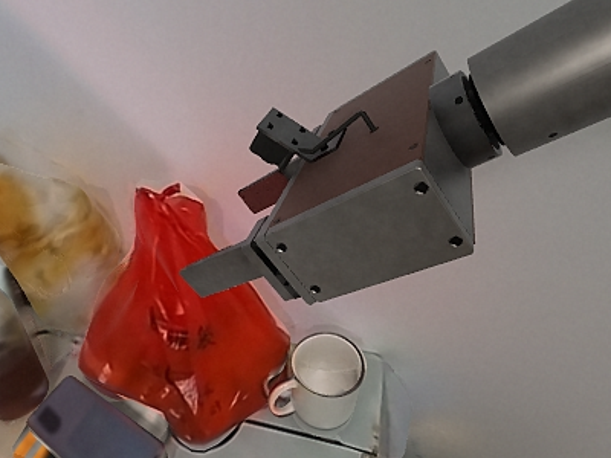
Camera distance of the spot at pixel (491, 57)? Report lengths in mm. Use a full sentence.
The spot at pixel (491, 57) is at a depth of 193 millimetres.
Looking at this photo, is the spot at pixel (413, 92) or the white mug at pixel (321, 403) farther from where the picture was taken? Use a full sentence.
Comparing the white mug at pixel (321, 403) and the spot at pixel (413, 92), the more distant object is the white mug at pixel (321, 403).
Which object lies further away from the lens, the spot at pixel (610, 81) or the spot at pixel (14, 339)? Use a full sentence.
Of the spot at pixel (610, 81) and the spot at pixel (14, 339), the one with the larger depth is the spot at pixel (14, 339).
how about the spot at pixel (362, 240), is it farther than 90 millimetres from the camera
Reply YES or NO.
YES.
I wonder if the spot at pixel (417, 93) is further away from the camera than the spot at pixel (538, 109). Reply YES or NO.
YES.
